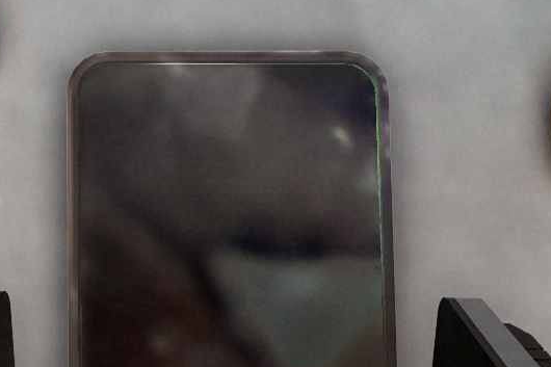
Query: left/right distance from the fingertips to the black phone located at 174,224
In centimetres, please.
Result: Approximately 1.1 cm to the left.
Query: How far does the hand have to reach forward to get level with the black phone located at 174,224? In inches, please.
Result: I'd say 1.0 in.
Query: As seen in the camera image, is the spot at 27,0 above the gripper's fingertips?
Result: Yes.
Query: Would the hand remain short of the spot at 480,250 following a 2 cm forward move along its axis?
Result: Yes
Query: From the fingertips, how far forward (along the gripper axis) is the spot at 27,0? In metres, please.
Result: Roughly 0.051 m ahead of the tips.
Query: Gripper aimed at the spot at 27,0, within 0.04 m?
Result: No
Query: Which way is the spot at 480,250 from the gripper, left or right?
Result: Right, as far as I can tell.
